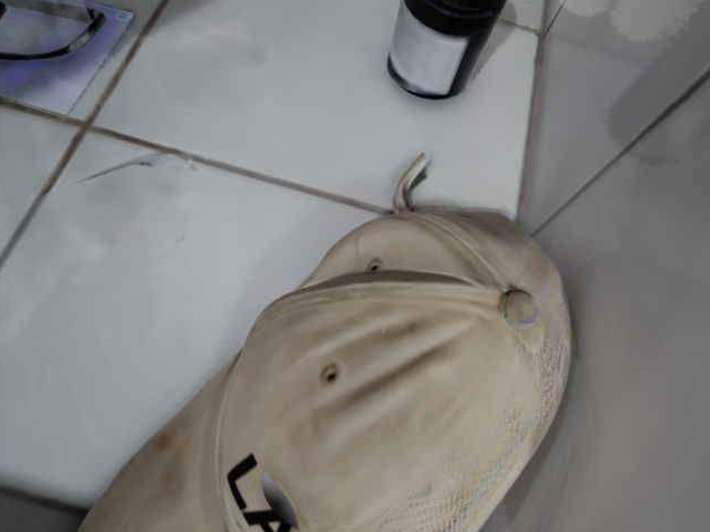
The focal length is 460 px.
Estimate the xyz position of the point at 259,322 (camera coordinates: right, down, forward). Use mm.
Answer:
(-41, 25, 200)

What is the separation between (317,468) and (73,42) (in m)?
0.304

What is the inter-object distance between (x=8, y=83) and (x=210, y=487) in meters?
0.292

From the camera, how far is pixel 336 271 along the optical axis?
0.686 feet

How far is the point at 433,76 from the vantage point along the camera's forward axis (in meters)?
0.315

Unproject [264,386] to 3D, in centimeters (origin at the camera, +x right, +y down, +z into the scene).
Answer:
(-3.4, 4.5, 17.4)

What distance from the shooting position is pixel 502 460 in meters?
0.159

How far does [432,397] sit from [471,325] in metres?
0.027

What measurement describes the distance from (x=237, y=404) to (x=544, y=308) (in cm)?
12.3

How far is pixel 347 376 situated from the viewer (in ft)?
0.508

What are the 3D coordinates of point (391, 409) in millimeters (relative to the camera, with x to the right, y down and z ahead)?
(11, 46, 147)

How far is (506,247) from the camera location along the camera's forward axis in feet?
0.599

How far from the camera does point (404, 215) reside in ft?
0.647

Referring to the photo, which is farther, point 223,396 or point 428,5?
point 428,5

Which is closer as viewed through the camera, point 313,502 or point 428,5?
point 313,502

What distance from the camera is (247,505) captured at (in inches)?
6.48

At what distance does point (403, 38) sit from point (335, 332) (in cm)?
22.8

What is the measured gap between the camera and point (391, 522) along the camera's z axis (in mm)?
147

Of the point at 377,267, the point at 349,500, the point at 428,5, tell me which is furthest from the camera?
the point at 428,5

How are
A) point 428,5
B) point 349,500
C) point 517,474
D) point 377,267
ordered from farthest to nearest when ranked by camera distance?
point 428,5 > point 377,267 > point 517,474 > point 349,500

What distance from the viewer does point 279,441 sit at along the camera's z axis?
15.8 centimetres

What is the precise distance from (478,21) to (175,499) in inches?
11.64

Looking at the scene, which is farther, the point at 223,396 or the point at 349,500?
the point at 223,396
